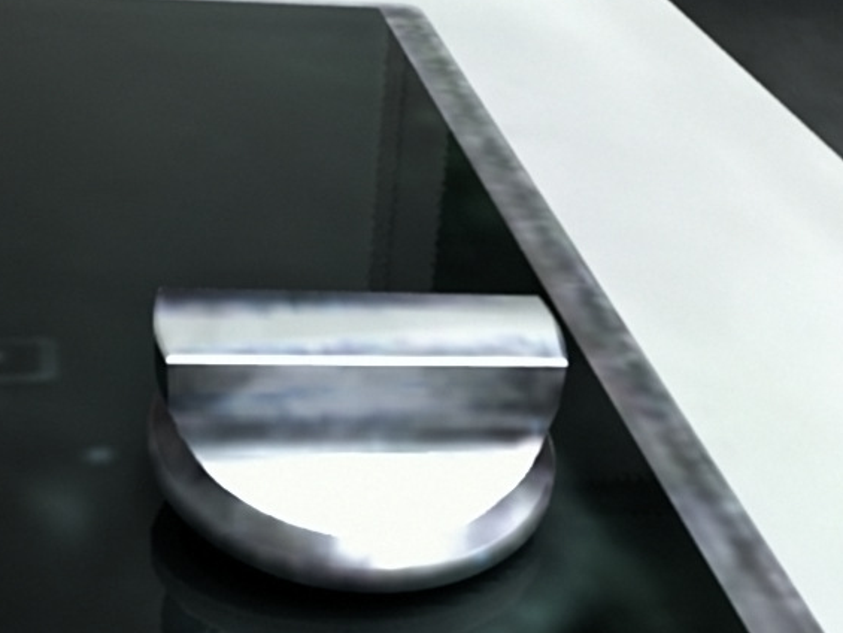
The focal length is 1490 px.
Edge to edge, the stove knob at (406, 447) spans 4 cm.
